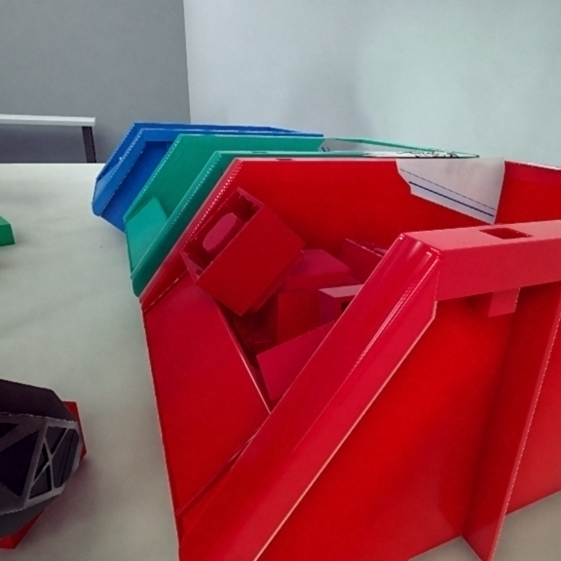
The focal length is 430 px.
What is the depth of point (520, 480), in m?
0.113
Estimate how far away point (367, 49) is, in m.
1.056
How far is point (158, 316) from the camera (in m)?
0.143
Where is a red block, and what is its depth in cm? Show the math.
Position in the image: (235, 275)
Opposite edges: (208, 293), (277, 216)
Apparent size = √((277 - 208)² + (293 - 216)²) = 103 px
Actual size ≈ 3.1 cm
Depth = focal length × actual size / apparent size = 430 × 3.1 / 103 = 12.9 cm
